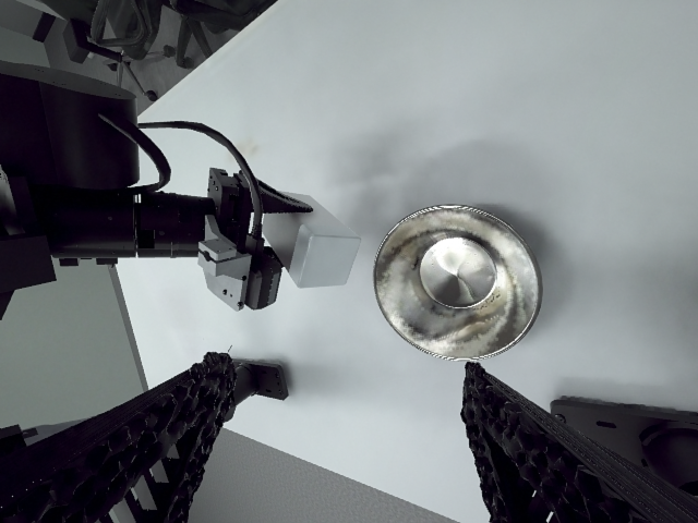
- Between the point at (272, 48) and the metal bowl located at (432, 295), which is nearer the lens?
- the metal bowl located at (432, 295)
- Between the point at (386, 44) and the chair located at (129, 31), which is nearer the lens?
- the point at (386, 44)
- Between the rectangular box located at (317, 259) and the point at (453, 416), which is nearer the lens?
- the rectangular box located at (317, 259)
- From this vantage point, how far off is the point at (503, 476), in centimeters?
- 7 cm
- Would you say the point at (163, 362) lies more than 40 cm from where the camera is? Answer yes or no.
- yes
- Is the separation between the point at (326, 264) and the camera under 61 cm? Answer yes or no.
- yes
